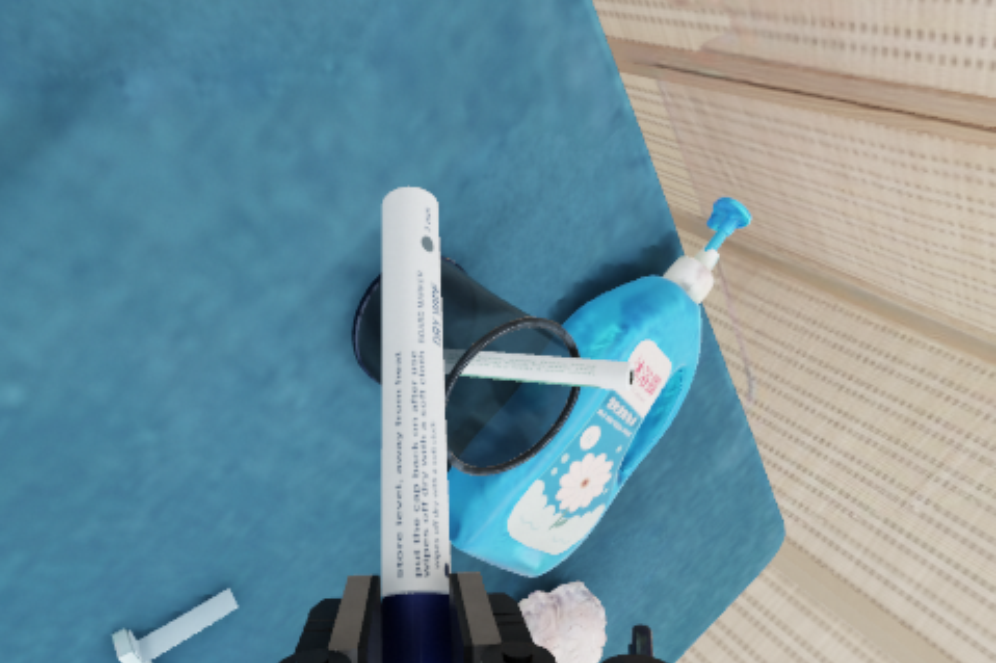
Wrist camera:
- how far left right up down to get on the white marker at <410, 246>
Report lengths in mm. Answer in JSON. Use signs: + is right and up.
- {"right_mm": 0, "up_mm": 84}
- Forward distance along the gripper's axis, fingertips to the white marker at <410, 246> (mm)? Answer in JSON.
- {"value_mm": 45}
